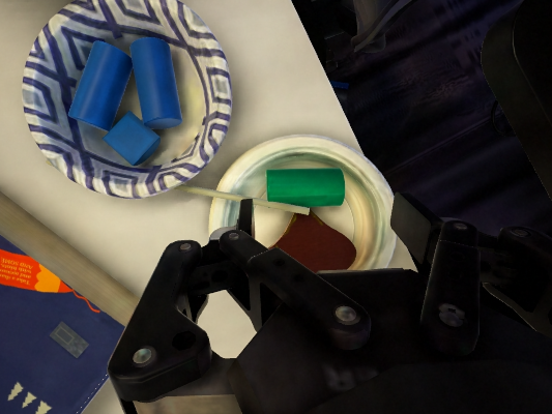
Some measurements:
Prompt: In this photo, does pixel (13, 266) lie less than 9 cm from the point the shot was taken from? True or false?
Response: False

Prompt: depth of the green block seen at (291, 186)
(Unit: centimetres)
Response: I'd estimate 22.6 cm.

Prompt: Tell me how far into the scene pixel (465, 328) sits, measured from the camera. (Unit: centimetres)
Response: Roughly 7.1 cm from the viewpoint.

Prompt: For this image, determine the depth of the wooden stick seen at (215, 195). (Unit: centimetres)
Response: 22.8 cm or so.

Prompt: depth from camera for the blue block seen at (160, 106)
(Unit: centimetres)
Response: The depth is 21.3 cm.

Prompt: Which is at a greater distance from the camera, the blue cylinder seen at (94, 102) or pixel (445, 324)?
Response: The blue cylinder seen at (94, 102) is the farther one.

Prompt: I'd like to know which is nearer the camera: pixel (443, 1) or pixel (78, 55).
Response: Pixel (78, 55), by the look of it.

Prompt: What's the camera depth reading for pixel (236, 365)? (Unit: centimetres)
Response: I'd say 7.1 cm.

